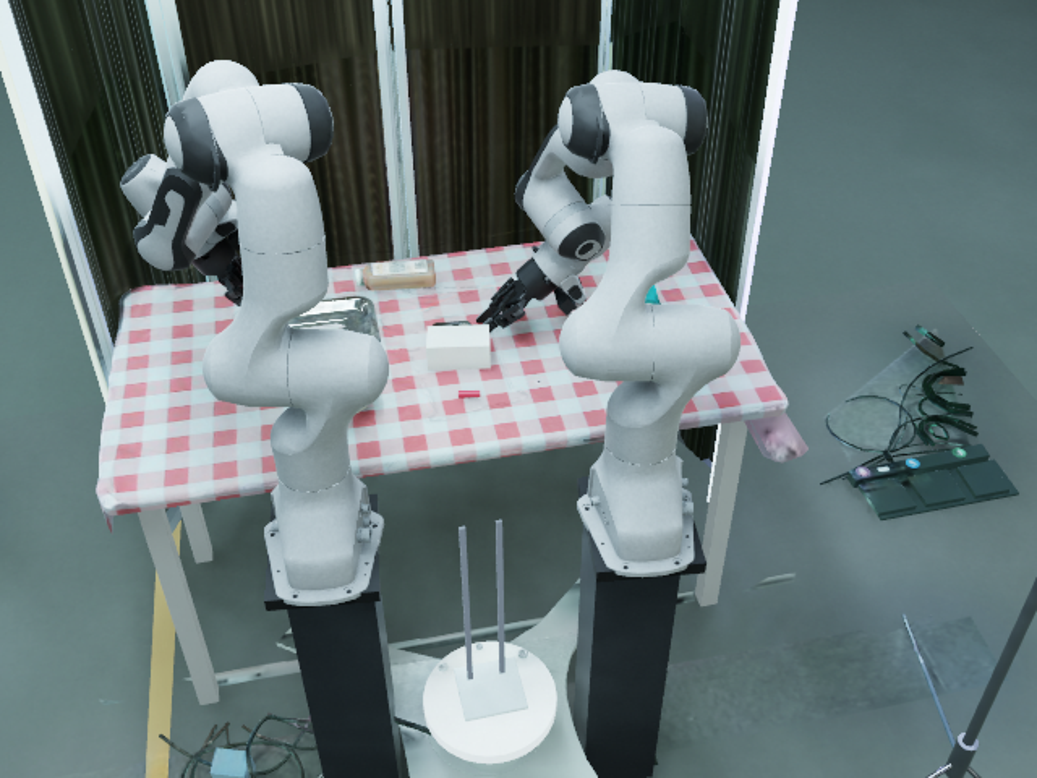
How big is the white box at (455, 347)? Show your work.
Real span ≈ 11.5 cm
Endpoints: (426, 348), (488, 346)
Apparent span = √((488 − 426)² + (348 − 346)²) = 62 px
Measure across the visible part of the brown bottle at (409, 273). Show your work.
Real span ≈ 14.5 cm
Endpoints: (363, 277), (435, 272)
Apparent span = √((435 − 363)² + (277 − 272)²) = 72 px
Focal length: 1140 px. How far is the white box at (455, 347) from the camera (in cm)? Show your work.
Depth = focal length × real span / apparent span = 1140 × 11.5 / 62 = 211.5 cm
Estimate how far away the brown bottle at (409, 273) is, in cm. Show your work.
Depth = focal length × real span / apparent span = 1140 × 14.5 / 72 = 229.6 cm
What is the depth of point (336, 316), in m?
2.252
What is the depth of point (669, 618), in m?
1.954
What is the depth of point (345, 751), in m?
2.114
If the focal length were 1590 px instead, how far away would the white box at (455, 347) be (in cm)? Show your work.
Depth = focal length × real span / apparent span = 1590 × 11.5 / 62 = 294.9 cm
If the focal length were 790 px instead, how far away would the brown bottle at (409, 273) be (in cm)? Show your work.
Depth = focal length × real span / apparent span = 790 × 14.5 / 72 = 159.1 cm
